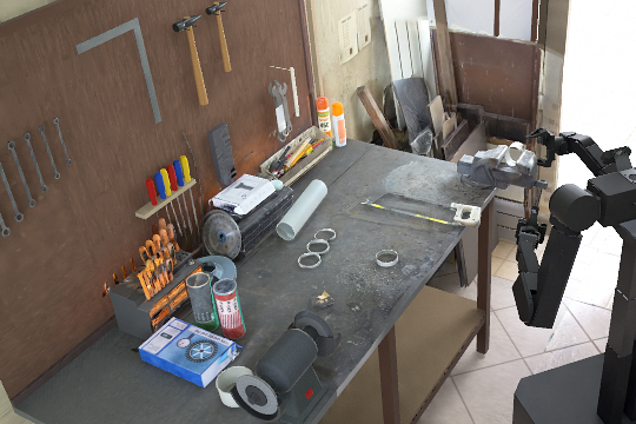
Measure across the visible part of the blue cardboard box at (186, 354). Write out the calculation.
Actual size ≈ 16.2 cm
Edges: (177, 375), (199, 327)
Apparent size = √((199 − 177)² + (375 − 327)²) = 53 px
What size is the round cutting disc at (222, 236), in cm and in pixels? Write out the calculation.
Actual size ≈ 14.7 cm
Edges: (218, 255), (227, 215)
Apparent size = √((227 − 218)² + (255 − 215)²) = 41 px
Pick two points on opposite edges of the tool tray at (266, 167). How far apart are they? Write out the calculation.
Actual size ≈ 12.1 cm
Edges: (287, 144), (306, 169)
Apparent size = √((306 − 287)² + (169 − 144)²) = 31 px
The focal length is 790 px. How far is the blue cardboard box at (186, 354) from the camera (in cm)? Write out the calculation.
Distance = focal length × actual size / apparent size = 790 × 16.2 / 53 = 241.5 cm
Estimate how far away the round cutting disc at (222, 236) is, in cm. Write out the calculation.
Distance = focal length × actual size / apparent size = 790 × 14.7 / 41 = 283.2 cm
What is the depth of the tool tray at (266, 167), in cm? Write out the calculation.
Distance = focal length × actual size / apparent size = 790 × 12.1 / 31 = 308.4 cm
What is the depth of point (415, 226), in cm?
280.6
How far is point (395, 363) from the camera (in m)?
2.631
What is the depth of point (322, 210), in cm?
293.1
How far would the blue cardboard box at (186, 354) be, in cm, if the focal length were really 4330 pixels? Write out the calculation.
Distance = focal length × actual size / apparent size = 4330 × 16.2 / 53 = 1323.5 cm
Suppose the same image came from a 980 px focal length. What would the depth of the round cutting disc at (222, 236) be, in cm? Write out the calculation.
Distance = focal length × actual size / apparent size = 980 × 14.7 / 41 = 351.4 cm
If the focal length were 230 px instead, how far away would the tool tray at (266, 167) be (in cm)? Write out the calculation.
Distance = focal length × actual size / apparent size = 230 × 12.1 / 31 = 89.8 cm
